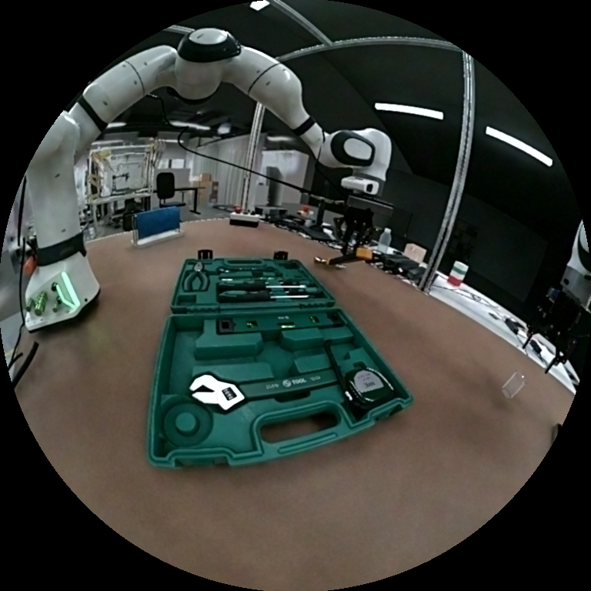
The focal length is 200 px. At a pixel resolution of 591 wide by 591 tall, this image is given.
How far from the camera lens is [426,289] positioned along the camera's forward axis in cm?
69.0

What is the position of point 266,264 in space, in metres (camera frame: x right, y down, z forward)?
(-0.081, -0.088, 0.567)

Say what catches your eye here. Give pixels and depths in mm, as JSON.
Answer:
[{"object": "green toolbox", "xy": [237, 293], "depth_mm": 377}, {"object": "blue rectangular panel", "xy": [148, 228], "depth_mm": 624}, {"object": "tape measure", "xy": [377, 392], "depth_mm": 241}, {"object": "level", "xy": [305, 322], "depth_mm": 363}, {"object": "wrench", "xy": [278, 388], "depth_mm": 233}]

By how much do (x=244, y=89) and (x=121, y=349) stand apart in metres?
0.571

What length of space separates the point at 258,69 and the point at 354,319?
60.2cm

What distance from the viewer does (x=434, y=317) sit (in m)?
0.551

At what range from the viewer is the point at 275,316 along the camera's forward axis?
36.3cm

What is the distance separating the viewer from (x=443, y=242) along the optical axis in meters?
0.594

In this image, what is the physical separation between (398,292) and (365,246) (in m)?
0.611

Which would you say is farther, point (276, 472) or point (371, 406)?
point (371, 406)

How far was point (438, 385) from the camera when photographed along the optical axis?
31.0cm

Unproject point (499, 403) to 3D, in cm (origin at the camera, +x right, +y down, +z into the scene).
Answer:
(47.4, 25.1, 25.4)

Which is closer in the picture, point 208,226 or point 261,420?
point 261,420

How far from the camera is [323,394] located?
0.782ft

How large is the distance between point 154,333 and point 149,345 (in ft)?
0.098

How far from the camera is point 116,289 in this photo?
1.244 feet

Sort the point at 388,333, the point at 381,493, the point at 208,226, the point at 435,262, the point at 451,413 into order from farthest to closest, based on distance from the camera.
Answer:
the point at 208,226, the point at 435,262, the point at 388,333, the point at 451,413, the point at 381,493

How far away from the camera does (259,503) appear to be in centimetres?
13.2
